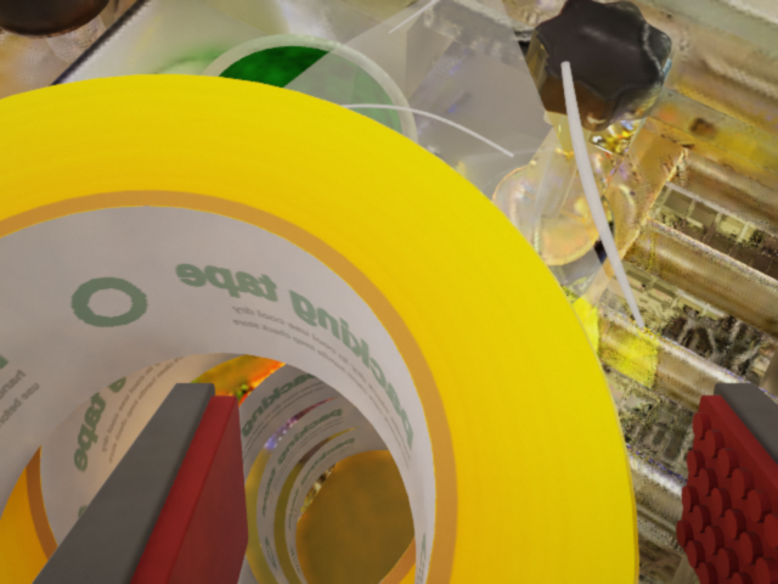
How much does the wrist need to advance for the fingertips to be even with pixel x=234, y=33? Tell me briefly.
Answer:
About 30.3 cm, forward only.
How much does the wrist need to advance for the fingertips to be even with pixel x=253, y=130? Tell me briefly.
Answer:
About 2.5 cm, forward only.
How much does the wrist need to advance for the fingertips to be even with pixel x=192, y=34? Tell me briefly.
Answer:
About 30.2 cm, forward only.
Alignment to pixel x=234, y=33, two components please: lateral and vertical. Tell me briefly.
Answer:
Correction is 8.2 cm left and 3.7 cm up.
Is pixel x=253, y=130 right of the gripper or left of it? Tell me briefly.
Answer:
Looks like left.
Left/right offset of pixel x=192, y=34 with respect to the end effector? Tell me briefly.
Answer:
About 10.1 cm left.
How much higher or lower than the tool line is pixel x=192, y=34, as seen by the wrist camera? Tell me briefly.
Answer:
3.6 cm up.
Say whether I should move up or down, in my camera's view, to point at pixel x=253, y=130. Tell me briefly.
Answer:
Camera frame says up.
